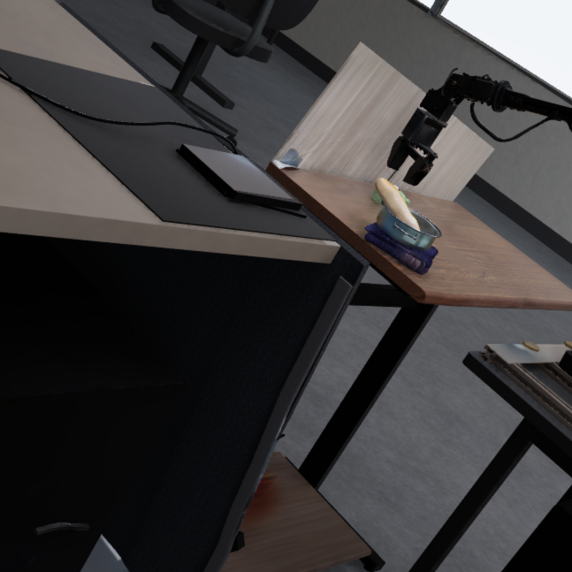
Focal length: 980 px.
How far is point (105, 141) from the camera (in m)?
1.141
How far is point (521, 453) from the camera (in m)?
1.312
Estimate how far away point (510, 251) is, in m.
1.831
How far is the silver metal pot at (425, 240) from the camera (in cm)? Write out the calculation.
True size ≈ 8.9 cm
Opposite edges: (379, 212), (434, 240)
Size in the image = √((434 − 379)² + (240 − 212)²) = 62 px
Distance = focal length × true size ÷ size in the image = 980 × 8.9 ÷ 62 = 140.7 cm
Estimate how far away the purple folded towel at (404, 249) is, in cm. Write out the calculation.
True size ≈ 10.7 cm
Opposite edges: (365, 229), (432, 263)
Size in the image = √((432 − 365)² + (263 − 229)²) = 75 px
Distance = focal length × true size ÷ size in the image = 980 × 10.7 ÷ 75 = 139.8 cm
